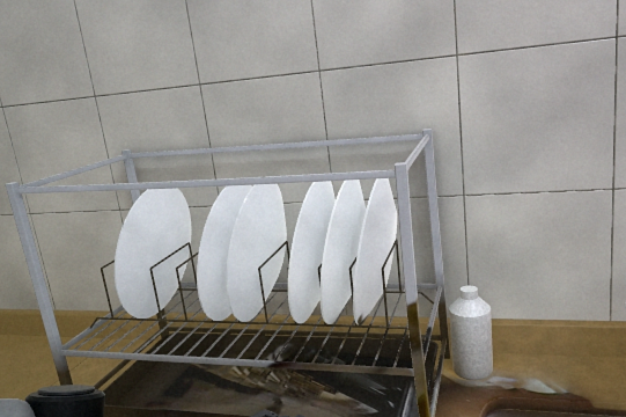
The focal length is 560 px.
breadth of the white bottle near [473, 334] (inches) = 2
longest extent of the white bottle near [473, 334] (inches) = 5
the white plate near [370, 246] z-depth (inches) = 26
